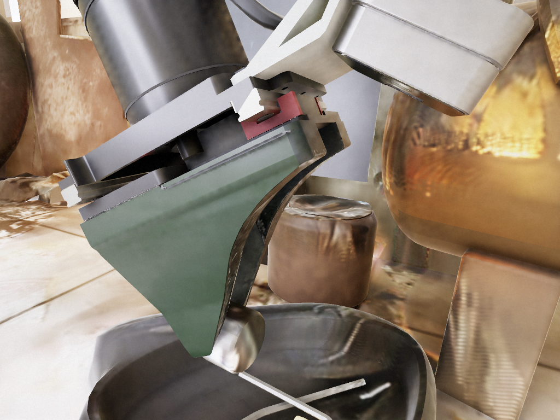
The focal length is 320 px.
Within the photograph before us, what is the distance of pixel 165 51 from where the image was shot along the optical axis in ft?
0.361

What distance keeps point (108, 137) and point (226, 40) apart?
62.9cm

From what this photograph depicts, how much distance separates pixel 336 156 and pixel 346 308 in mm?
179

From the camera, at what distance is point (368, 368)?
9.64 inches

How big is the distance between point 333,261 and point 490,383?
152 mm

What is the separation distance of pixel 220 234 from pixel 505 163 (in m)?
0.168

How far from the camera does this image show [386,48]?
0.080 m

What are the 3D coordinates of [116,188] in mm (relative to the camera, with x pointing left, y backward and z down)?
(68, -133, -9)

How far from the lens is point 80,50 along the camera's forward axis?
62.9cm

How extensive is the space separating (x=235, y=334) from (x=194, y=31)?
127 mm

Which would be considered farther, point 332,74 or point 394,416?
point 394,416

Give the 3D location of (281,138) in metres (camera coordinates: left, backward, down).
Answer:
(0.000, -0.092, -0.020)

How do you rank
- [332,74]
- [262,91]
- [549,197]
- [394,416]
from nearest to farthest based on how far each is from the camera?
[262,91], [332,74], [549,197], [394,416]

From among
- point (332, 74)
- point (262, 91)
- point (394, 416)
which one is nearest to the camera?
point (262, 91)

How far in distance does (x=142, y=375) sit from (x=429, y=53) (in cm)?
23.1

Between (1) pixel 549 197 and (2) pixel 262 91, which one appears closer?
(2) pixel 262 91

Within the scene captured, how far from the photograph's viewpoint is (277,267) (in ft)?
1.160

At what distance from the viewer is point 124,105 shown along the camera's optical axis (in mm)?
123

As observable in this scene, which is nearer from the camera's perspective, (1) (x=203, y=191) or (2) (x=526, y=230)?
(1) (x=203, y=191)

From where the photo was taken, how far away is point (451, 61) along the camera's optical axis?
0.076 meters

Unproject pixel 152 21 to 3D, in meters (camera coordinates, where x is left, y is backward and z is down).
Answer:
(0.043, -0.109, -0.064)

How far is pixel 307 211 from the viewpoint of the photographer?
1.156 feet

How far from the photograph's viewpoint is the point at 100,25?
114mm
